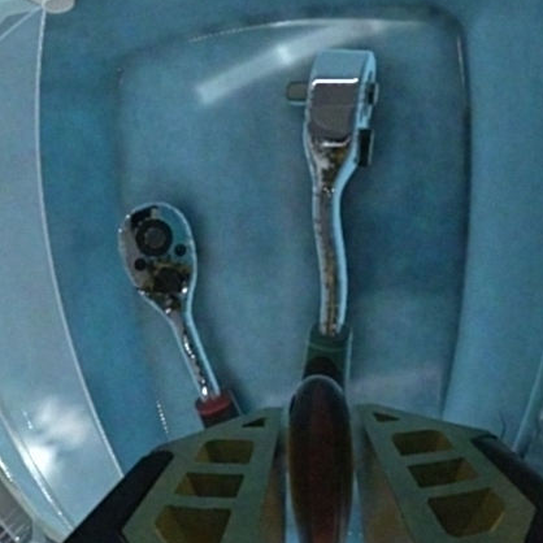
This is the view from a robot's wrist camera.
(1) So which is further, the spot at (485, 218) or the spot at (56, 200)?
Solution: The spot at (56, 200)
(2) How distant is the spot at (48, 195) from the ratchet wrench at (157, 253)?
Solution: 49 mm
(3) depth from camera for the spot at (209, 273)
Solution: 142 mm
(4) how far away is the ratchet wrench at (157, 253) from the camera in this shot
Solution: 123 mm
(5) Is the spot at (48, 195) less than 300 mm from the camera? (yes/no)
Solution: Yes
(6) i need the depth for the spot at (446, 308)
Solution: 113 mm
